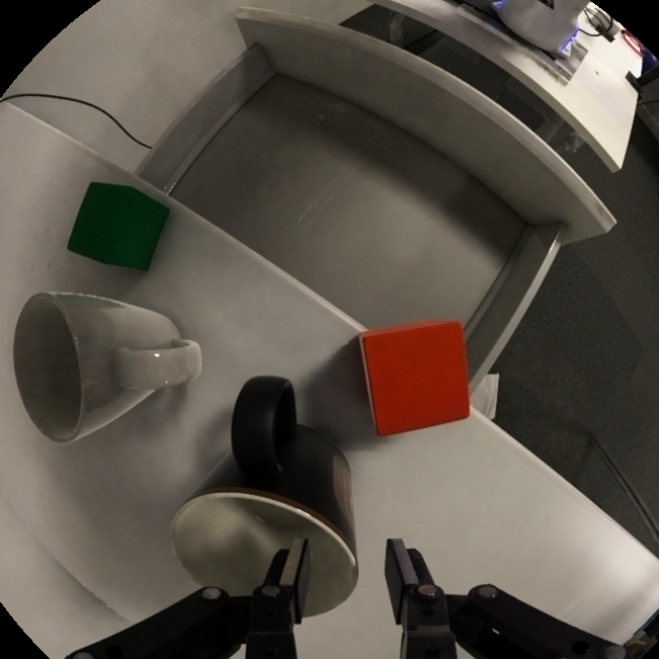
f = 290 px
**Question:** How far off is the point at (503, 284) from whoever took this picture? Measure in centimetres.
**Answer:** Around 35.1 cm

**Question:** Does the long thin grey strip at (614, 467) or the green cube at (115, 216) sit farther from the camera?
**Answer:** The long thin grey strip

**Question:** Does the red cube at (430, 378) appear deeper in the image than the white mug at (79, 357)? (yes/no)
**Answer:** Yes

